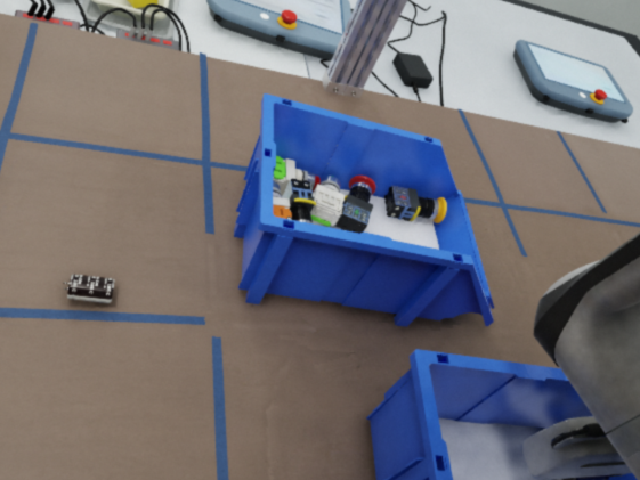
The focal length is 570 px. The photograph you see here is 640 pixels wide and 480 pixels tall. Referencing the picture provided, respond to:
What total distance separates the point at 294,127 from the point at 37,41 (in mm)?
402

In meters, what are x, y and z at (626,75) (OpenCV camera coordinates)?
(0.905, -0.484, 1.675)

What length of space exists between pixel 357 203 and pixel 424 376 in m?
0.282

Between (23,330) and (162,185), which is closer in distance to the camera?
(23,330)

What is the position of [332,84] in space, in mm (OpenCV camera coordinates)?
(21, -260, 951)

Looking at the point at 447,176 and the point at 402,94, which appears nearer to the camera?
the point at 447,176

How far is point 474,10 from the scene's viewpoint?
1.572 metres

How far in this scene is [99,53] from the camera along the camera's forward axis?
2.696ft

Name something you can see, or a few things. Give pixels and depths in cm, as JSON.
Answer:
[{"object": "blue bin", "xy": [458, 265], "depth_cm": 60.8}, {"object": "red push button", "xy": [353, 203], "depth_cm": 71.9}]

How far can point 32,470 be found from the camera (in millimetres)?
476

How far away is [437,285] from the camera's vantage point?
0.636 metres

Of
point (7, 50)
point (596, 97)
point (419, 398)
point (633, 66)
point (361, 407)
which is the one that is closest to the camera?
point (419, 398)

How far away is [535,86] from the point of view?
1.346 meters

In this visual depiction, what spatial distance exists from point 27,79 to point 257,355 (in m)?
0.476

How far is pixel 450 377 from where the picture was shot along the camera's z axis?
53.6 centimetres

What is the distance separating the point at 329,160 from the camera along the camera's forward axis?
735mm

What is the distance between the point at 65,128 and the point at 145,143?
0.318 ft

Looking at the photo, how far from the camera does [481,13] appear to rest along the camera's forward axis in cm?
158.2
